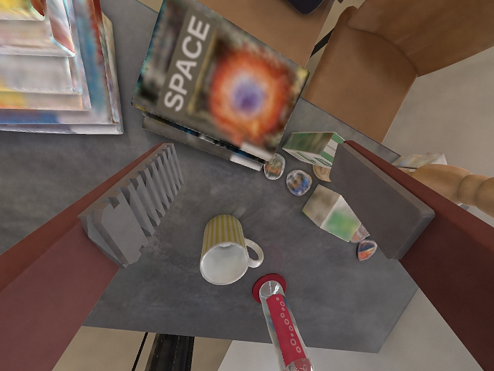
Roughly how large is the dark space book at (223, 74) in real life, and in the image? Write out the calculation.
True size ≈ 22.8 cm
Edge pixels: (149, 44), (296, 104)
Size in the image = √((296 - 149)² + (104 - 44)²) = 159 px
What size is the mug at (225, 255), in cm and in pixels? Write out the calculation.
True size ≈ 11.0 cm
Edge pixels: (204, 228), (242, 275)
Size in the image = √((242 - 204)² + (275 - 228)²) = 60 px
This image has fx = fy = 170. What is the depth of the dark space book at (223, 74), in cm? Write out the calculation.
Depth = focal length × true size / size in the image = 170 × 22.8 / 159 = 24.4 cm
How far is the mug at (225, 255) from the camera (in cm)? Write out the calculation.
Depth = focal length × true size / size in the image = 170 × 11.0 / 60 = 31.2 cm
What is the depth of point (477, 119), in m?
0.56
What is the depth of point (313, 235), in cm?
40.6
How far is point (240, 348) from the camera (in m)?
1.25
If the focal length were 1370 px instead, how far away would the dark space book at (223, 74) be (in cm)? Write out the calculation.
Depth = focal length × true size / size in the image = 1370 × 22.8 / 159 = 196.5 cm
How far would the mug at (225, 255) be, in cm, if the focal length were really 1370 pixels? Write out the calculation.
Depth = focal length × true size / size in the image = 1370 × 11.0 / 60 = 251.2 cm
